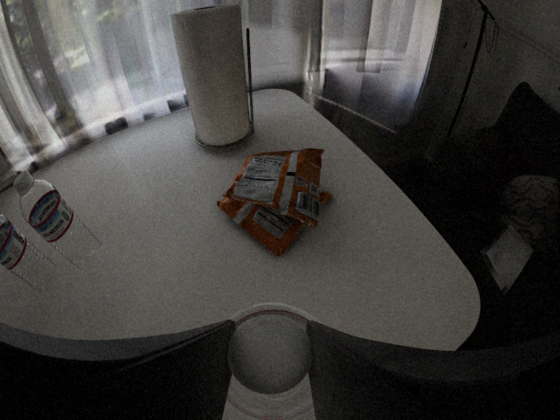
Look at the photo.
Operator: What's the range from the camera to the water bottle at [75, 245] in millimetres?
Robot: 267 mm
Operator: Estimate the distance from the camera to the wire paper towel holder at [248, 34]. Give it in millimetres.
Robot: 358 mm
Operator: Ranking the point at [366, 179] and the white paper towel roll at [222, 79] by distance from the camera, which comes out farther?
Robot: The point at [366, 179]
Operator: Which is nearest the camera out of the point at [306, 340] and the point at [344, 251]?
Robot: The point at [306, 340]
